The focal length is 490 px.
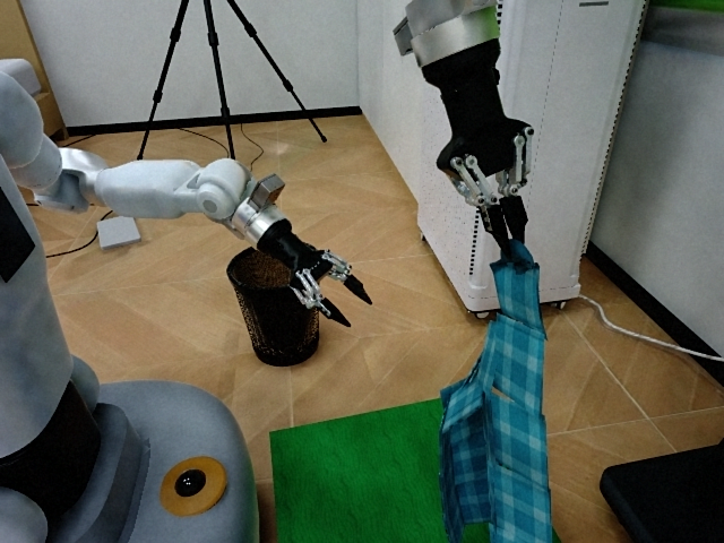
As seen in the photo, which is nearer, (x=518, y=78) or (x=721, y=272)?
(x=518, y=78)

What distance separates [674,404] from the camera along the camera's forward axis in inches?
45.21

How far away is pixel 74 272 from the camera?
5.640ft

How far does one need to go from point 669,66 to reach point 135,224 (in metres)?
1.876

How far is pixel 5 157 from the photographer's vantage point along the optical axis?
615 mm

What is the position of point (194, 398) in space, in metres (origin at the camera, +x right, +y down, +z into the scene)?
(-0.294, 0.223, 0.857)

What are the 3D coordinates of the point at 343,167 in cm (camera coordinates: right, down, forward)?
(-9.4, -52.2, 247.5)

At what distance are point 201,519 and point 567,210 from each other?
3.462 feet

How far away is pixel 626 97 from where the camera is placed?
4.678ft

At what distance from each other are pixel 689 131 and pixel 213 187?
3.791ft

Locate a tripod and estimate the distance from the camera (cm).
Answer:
(214, 44), 210.0 cm

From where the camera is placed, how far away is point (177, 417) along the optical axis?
2.673 feet

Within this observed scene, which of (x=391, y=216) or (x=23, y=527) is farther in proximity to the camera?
(x=391, y=216)

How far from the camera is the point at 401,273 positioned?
1651 mm

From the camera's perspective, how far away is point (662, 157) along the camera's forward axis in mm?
1313

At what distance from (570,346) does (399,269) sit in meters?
0.593

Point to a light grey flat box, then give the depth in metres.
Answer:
[108, 229], 1.948 metres

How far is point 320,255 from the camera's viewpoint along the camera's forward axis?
0.811 meters

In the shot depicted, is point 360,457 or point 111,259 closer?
point 360,457
